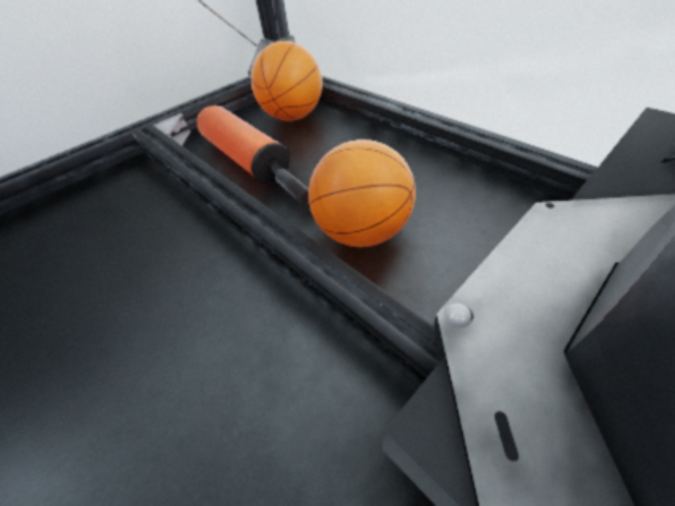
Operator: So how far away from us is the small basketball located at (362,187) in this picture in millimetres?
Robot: 167 mm
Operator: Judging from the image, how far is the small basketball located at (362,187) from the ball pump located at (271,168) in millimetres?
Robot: 114 mm
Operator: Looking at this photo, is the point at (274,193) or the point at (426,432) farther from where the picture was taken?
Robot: the point at (274,193)
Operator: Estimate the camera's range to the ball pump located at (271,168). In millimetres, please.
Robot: 255 mm
